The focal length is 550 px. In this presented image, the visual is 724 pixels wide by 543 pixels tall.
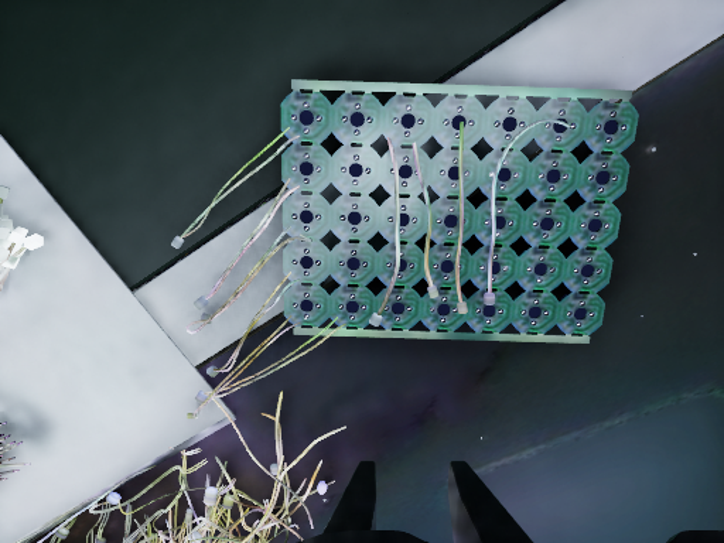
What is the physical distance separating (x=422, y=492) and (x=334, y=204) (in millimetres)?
156

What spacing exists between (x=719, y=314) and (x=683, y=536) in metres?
0.24

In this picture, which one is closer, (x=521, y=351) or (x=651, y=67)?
(x=651, y=67)

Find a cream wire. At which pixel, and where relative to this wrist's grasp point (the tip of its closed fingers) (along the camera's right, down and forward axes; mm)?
(461, 310), offset (26, -39, 71)

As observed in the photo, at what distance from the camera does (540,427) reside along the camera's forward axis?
10.34 inches

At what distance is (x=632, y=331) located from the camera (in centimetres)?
24.7

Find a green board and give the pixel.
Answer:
(354, 118)

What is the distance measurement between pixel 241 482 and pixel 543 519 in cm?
15.4

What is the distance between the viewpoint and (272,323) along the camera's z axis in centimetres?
24.7

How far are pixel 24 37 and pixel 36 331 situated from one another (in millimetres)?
122

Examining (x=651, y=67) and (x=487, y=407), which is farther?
(x=487, y=407)

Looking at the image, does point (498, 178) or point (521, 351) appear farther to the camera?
point (521, 351)

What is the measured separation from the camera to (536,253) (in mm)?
216

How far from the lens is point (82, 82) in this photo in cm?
21.5

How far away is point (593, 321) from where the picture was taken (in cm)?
22.4

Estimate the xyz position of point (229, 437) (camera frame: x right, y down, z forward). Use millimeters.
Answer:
(-64, 80, 265)

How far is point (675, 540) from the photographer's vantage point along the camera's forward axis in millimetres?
39

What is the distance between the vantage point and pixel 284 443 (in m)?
0.27

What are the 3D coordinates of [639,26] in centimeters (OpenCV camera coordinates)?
(10.4, -9.2, 20.7)
